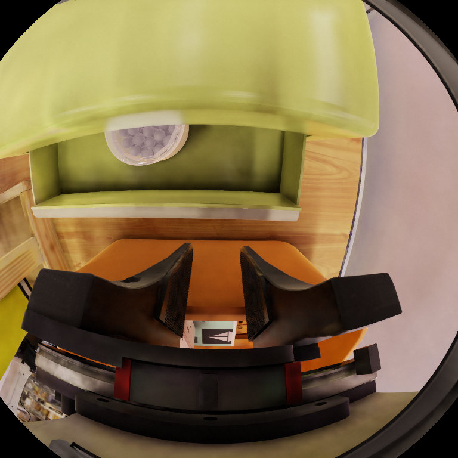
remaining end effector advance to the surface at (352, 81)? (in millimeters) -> 6
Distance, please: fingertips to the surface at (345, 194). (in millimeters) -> 250
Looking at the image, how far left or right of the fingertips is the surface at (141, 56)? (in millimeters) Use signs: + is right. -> -27
